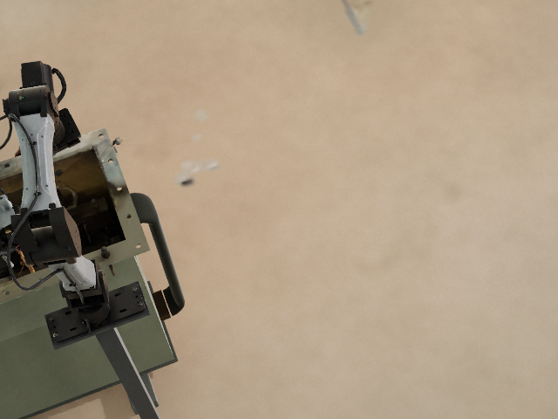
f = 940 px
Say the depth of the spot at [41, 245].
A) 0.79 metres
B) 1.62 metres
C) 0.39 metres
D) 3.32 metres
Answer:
B) 1.62 metres
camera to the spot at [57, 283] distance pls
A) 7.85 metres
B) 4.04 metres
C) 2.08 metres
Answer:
C) 2.08 metres
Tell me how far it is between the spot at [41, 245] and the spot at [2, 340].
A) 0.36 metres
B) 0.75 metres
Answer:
B) 0.75 metres
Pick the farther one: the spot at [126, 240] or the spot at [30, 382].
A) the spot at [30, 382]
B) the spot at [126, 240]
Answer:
A) the spot at [30, 382]
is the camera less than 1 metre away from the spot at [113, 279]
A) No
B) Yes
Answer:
A) No
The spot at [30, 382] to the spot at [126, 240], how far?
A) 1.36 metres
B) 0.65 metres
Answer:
B) 0.65 metres
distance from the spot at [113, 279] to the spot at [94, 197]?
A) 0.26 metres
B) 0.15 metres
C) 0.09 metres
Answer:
A) 0.26 metres
